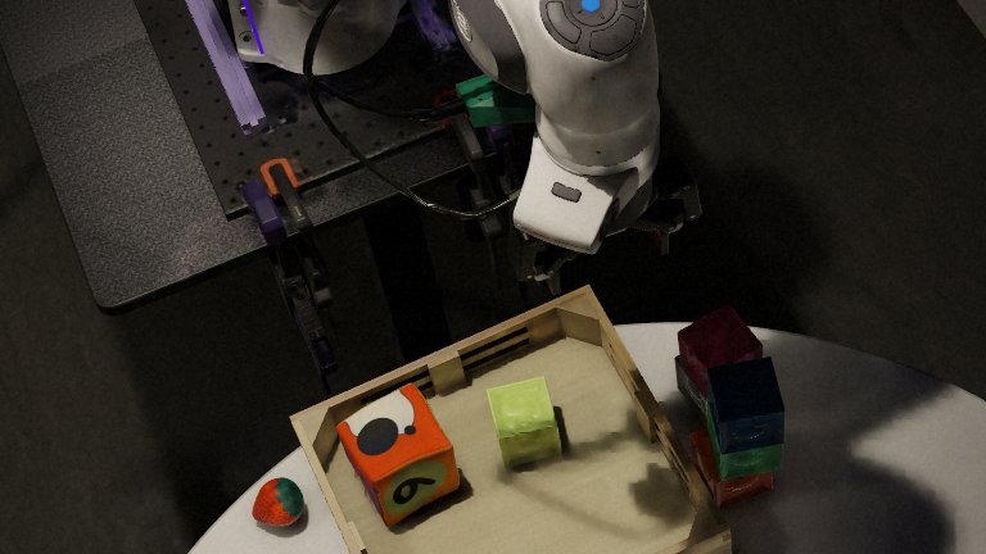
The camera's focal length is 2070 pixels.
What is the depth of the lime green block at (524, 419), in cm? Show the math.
Physical size: about 7.3 cm
Endpoints: (515, 382), (534, 460)
Apparent size = sqrt((534 - 515)^2 + (460 - 382)^2) = 80 px
Distance = focal length * physical size / apparent size = 2070 * 7.3 / 80 = 188.9 cm
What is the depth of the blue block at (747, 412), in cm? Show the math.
Physical size: about 7.4 cm
Endpoints: (738, 363), (755, 448)
Apparent size = sqrt((755 - 738)^2 + (448 - 363)^2) = 87 px
Distance = focal length * physical size / apparent size = 2070 * 7.4 / 87 = 176.1 cm
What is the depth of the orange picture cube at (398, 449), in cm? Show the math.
Physical size: about 10.3 cm
Endpoints: (372, 402), (428, 502)
Apparent size = sqrt((428 - 372)^2 + (502 - 402)^2) = 115 px
Distance = focal length * physical size / apparent size = 2070 * 10.3 / 115 = 185.4 cm
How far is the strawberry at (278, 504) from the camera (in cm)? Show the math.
Physical size: about 4.4 cm
Endpoints: (272, 525), (287, 478)
Apparent size = sqrt((287 - 272)^2 + (525 - 478)^2) = 49 px
Distance = focal length * physical size / apparent size = 2070 * 4.4 / 49 = 185.9 cm
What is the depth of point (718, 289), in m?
2.819
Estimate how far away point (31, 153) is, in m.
3.097
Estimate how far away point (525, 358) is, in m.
1.920
